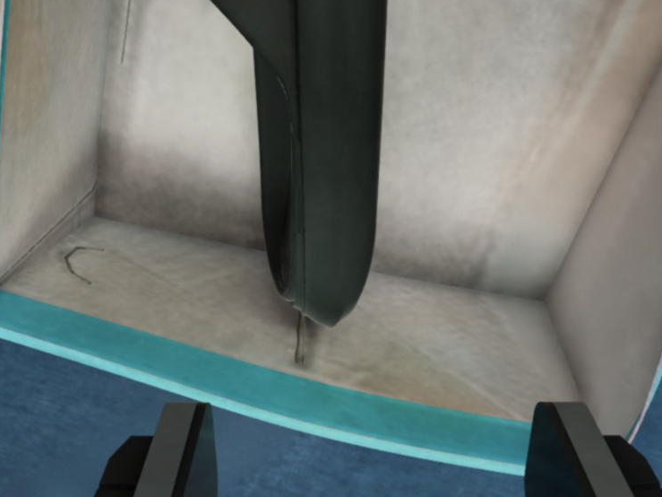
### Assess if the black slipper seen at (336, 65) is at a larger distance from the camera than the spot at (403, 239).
no

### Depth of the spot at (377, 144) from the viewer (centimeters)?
18.7

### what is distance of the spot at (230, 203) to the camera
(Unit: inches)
11.6

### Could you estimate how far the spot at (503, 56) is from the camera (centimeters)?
26.4

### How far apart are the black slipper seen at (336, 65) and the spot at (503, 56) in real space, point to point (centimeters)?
11.3

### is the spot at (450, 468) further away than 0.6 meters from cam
no

